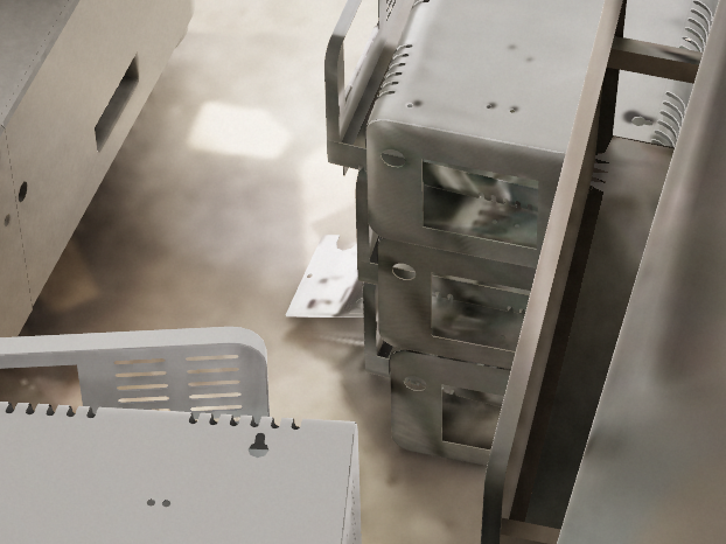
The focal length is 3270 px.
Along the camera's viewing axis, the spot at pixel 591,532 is 1.34m out.
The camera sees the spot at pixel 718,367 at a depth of 1.40m.
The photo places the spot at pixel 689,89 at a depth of 2.04m.
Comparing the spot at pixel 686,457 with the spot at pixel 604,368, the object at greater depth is the spot at pixel 604,368.
